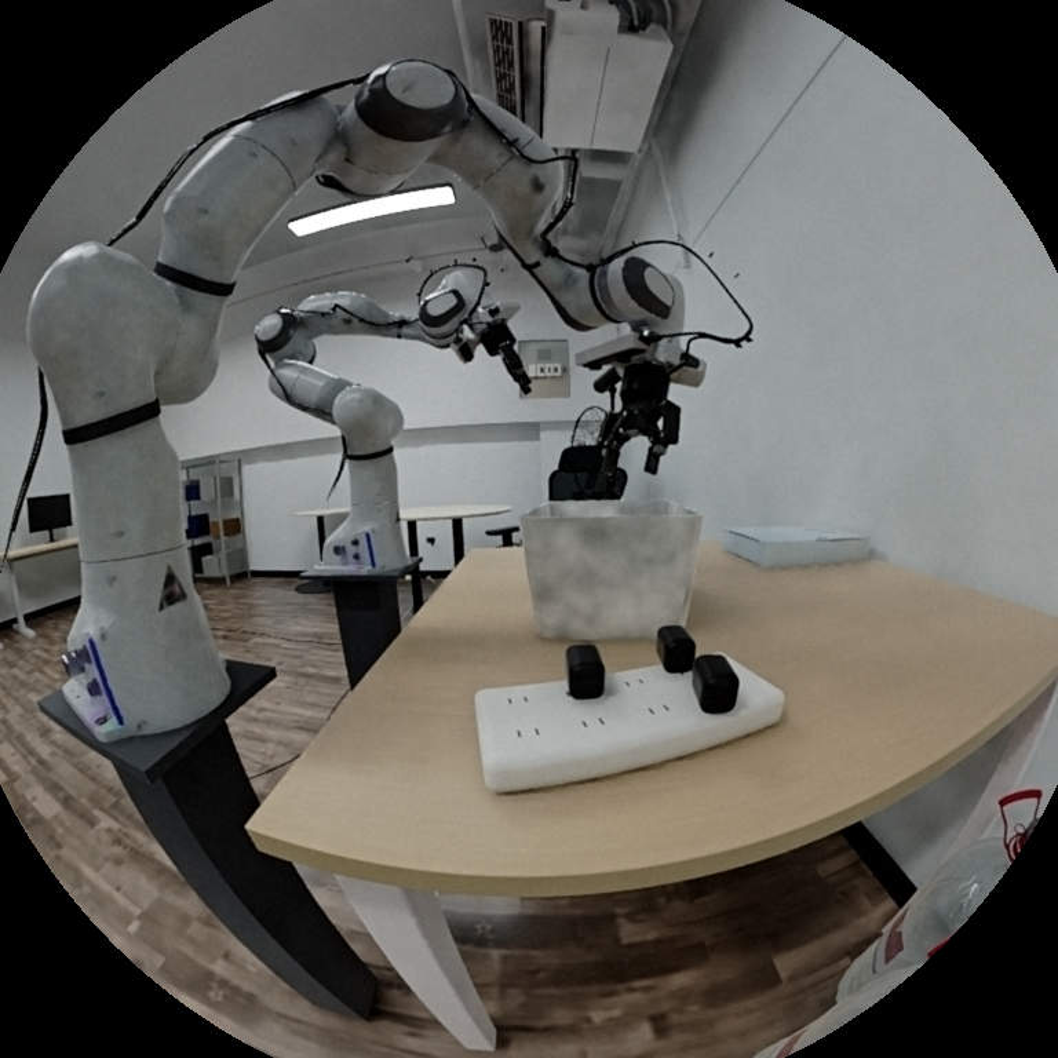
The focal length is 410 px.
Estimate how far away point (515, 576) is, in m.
0.811
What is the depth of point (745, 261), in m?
1.169
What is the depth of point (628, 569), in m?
0.445
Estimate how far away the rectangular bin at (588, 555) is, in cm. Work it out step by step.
Physical size ≈ 19.9 cm
Opposite edges: (526, 570), (695, 570)
Size in pixels = 695 − 526 = 169 px
Distance from the camera = focal length × physical size / size in pixels = 410 × 19.9 / 169 = 48.3 cm
